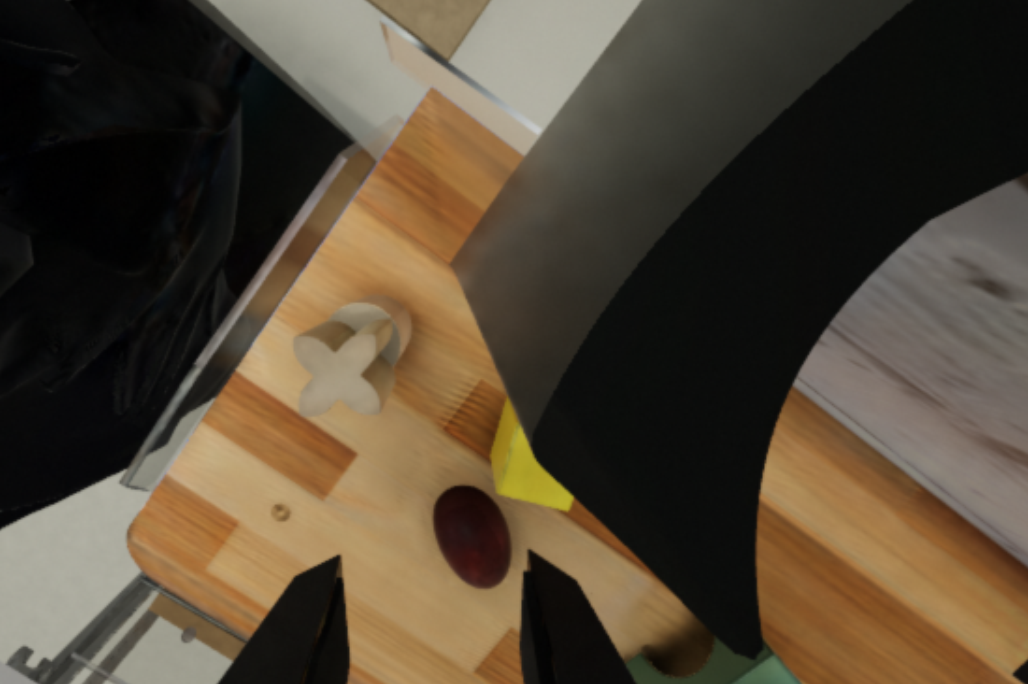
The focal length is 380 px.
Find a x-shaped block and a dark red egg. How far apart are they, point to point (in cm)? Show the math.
X-shaped block: at (356, 359), depth ≈ 10.9 cm
Dark red egg: at (477, 516), depth ≈ 16.2 cm
Difference in the image plane ≈ 8.4 cm
Depth difference = 16.2 − 10.9 = 5.3 cm
Straight-line distance = √(difference in the image plane² + depth difference²) = √(8.4² + 5.3²) = 9.9 cm
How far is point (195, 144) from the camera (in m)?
0.24
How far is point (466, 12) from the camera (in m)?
0.63
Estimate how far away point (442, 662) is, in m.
0.18
